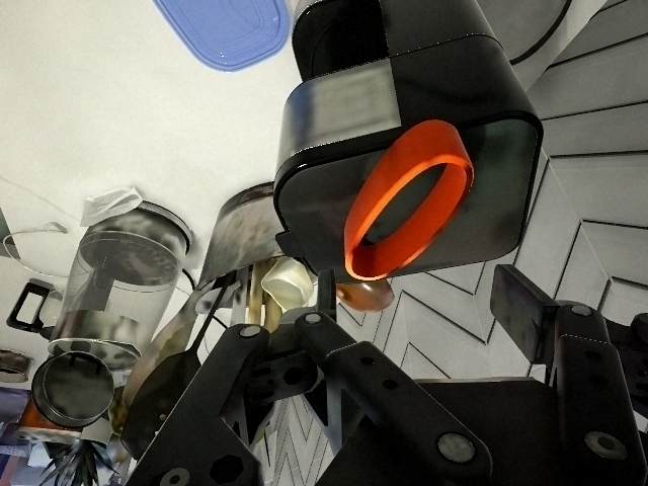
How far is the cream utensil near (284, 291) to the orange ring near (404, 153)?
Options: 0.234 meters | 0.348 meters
0.348 meters
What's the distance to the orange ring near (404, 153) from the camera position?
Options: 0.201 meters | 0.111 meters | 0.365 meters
0.201 meters
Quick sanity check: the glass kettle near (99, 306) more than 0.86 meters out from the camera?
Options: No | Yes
No
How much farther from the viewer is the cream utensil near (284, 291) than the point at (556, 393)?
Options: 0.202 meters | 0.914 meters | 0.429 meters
0.429 meters
